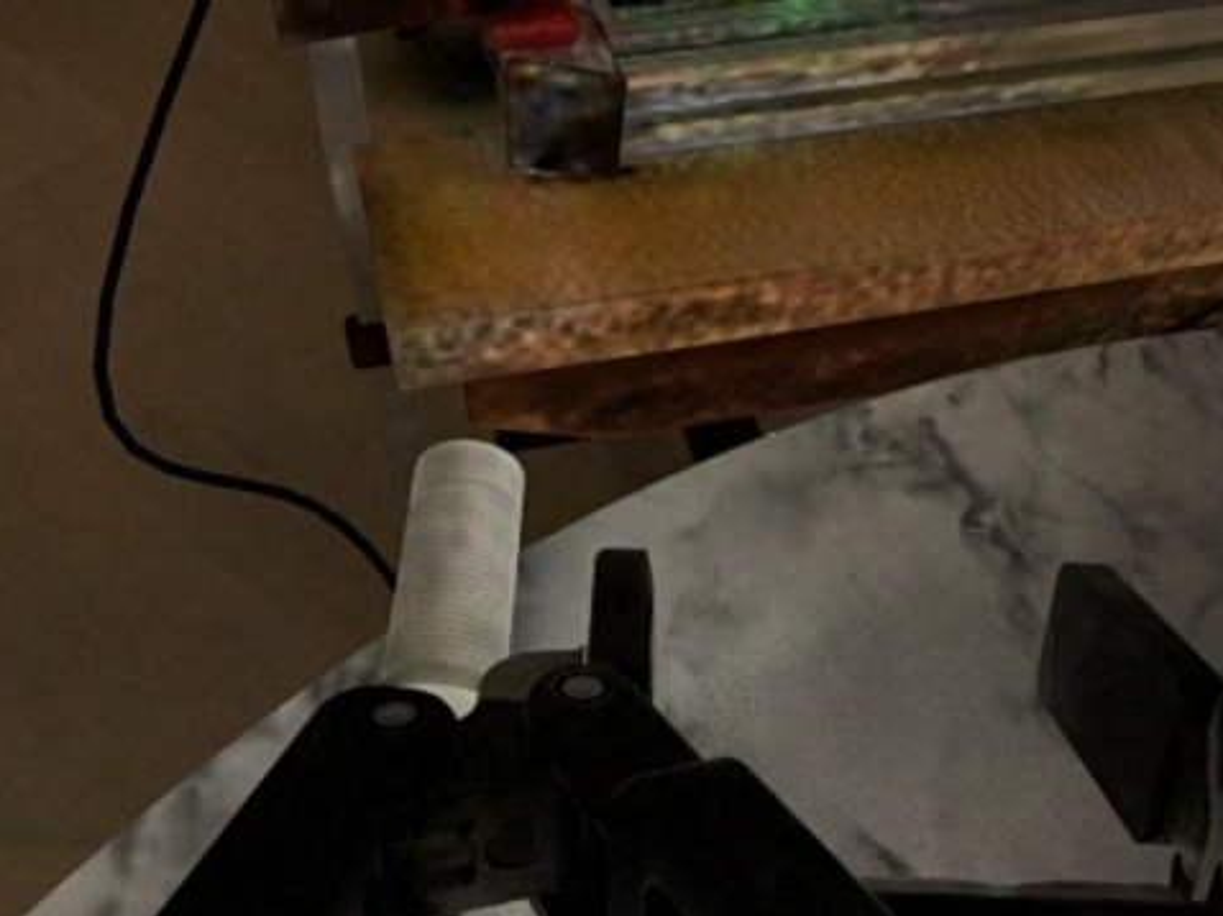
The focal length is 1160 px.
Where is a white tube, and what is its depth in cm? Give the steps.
Location: (472, 628)
Endpoints: (401, 558), (513, 578)
Size in the image = sqrt((513 - 401)^2 + (578 - 558)^2) = 114 px
Actual size ≈ 2.7 cm
Distance from the camera = focal length * actual size / size in the image = 1160 * 2.7 / 114 = 27.5 cm
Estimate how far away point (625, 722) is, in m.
0.111
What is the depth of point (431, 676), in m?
0.253
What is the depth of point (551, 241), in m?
0.410
